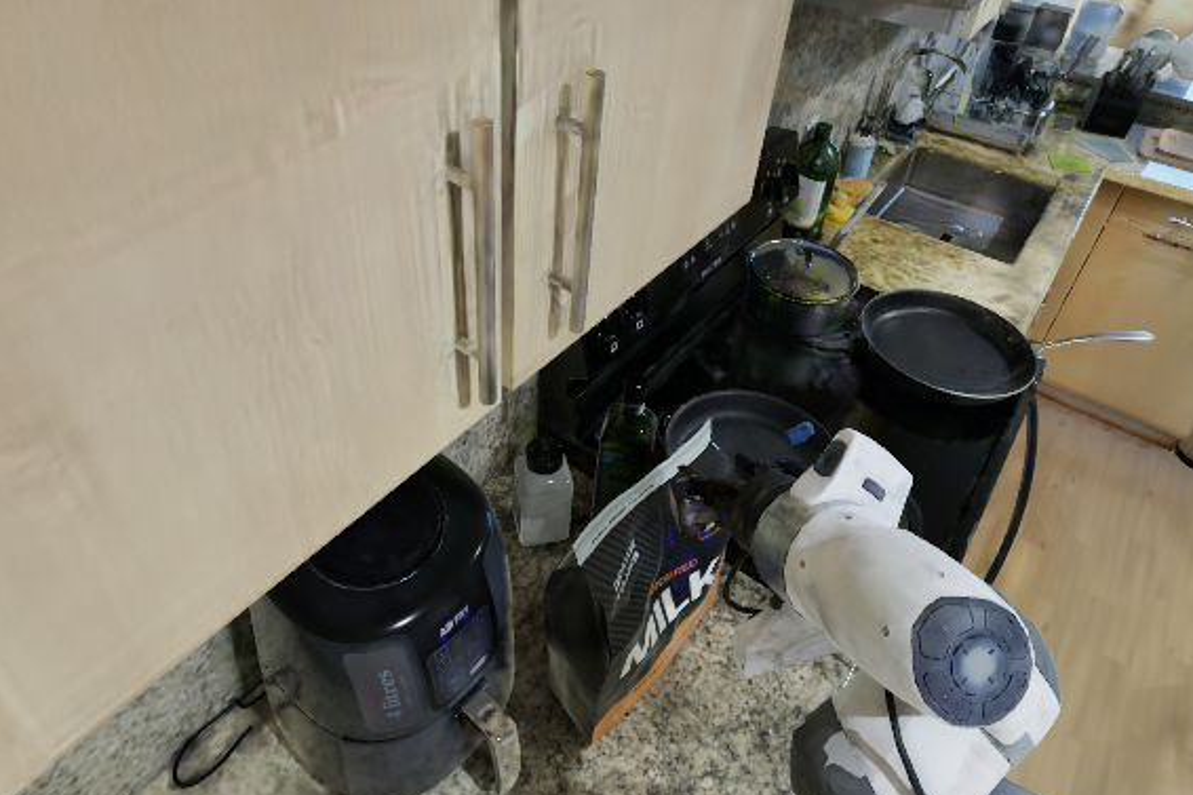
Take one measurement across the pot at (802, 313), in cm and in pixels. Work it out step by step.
Real span ~ 20.4 cm
Edges: (741, 290), (846, 316)
Span in pixels = sqrt((846 - 741)**2 + (316 - 290)**2) = 108 px
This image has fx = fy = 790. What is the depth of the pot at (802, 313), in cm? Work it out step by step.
Distance from the camera = focal length * real span / span in pixels = 790 * 20.4 / 108 = 149.2 cm
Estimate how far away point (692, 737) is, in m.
0.99
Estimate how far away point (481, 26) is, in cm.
42.8
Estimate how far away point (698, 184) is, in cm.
75.4
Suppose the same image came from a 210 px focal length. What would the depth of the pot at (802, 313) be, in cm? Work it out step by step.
Distance from the camera = focal length * real span / span in pixels = 210 * 20.4 / 108 = 39.7 cm
